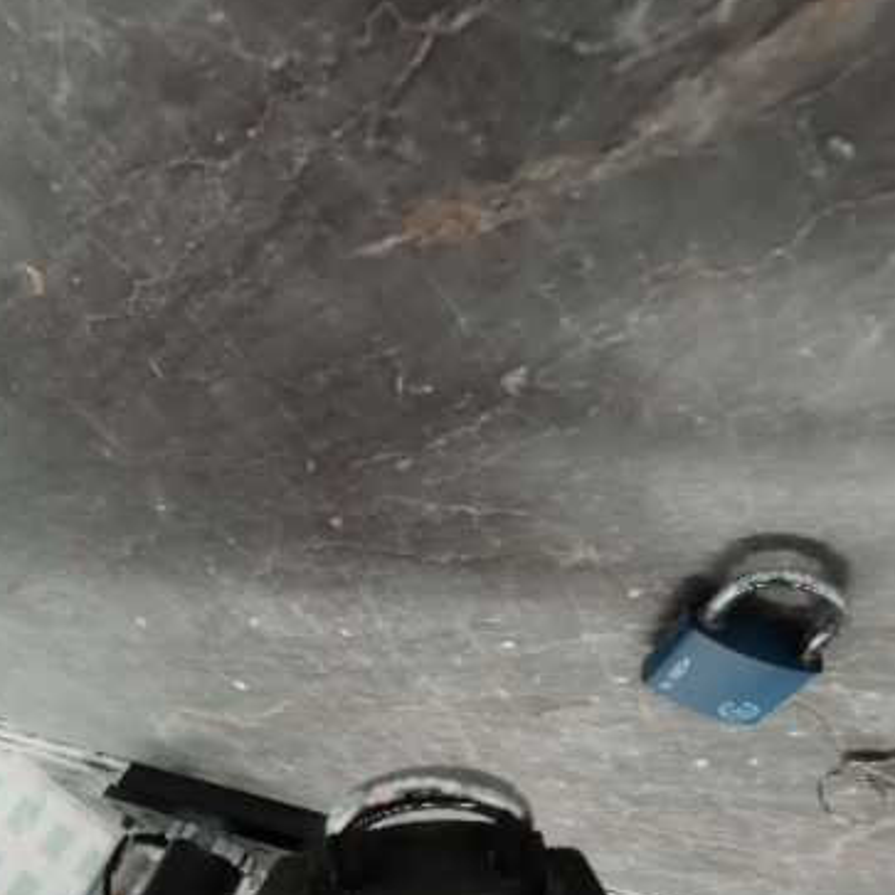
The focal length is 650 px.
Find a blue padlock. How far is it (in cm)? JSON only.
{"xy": [726, 679], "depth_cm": 18.1}
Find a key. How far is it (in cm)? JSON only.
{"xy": [851, 770], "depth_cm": 21.1}
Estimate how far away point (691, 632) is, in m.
0.18
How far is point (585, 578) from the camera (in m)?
0.20
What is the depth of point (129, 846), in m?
0.78
